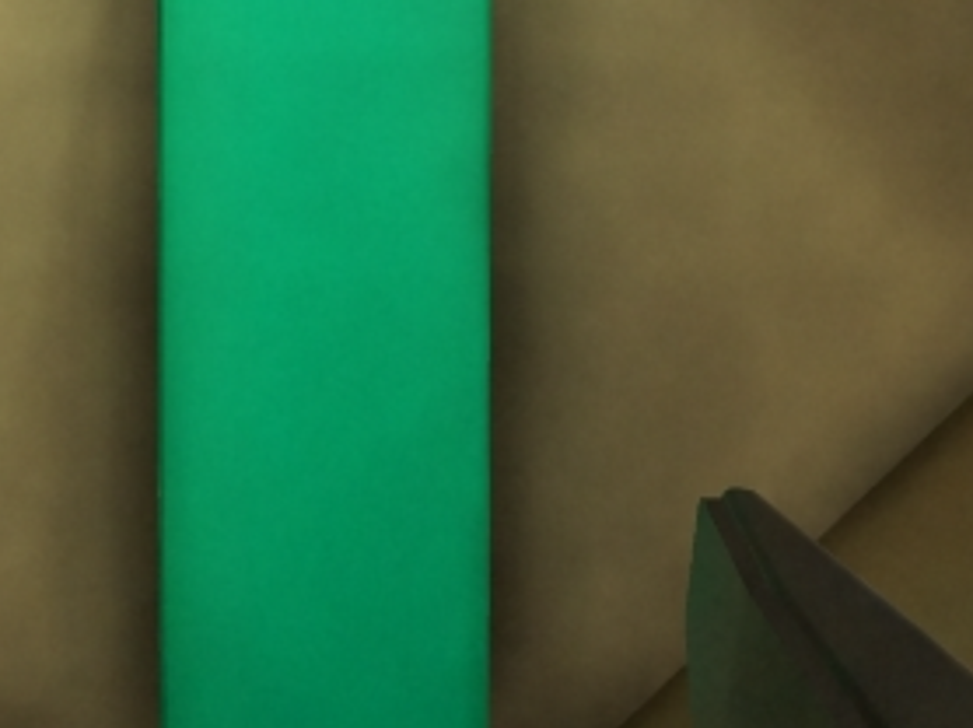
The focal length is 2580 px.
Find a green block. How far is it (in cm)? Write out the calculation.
Pixel: (271, 47)
Endpoints: (157, 264), (489, 264)
Apparent size = 489 - 157 = 332 px
Real size ≈ 2.8 cm
Depth = focal length * real size / apparent size = 2580 * 2.8 / 332 = 21.8 cm
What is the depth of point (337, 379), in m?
0.220
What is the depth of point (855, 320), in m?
0.240
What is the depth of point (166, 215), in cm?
21.8
